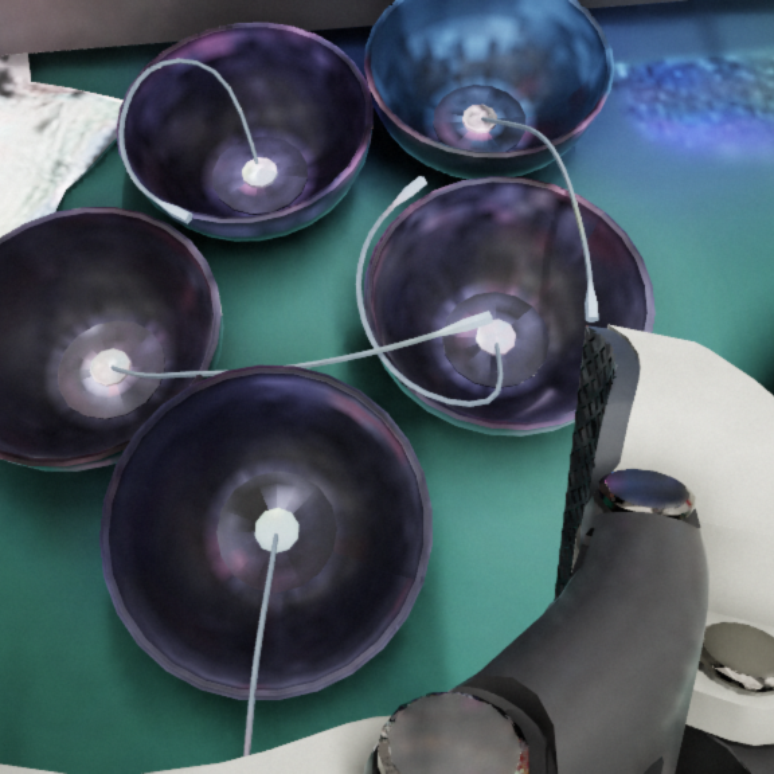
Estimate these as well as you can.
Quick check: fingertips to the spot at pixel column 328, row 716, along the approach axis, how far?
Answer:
about 1.2 inches
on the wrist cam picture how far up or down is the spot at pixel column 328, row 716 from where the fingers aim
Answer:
3.7 inches down
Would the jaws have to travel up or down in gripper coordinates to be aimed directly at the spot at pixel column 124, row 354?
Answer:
down
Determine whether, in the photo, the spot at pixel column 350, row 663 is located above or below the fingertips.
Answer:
below
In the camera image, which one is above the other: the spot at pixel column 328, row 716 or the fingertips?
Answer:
the fingertips
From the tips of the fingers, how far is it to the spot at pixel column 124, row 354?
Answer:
about 4.6 inches
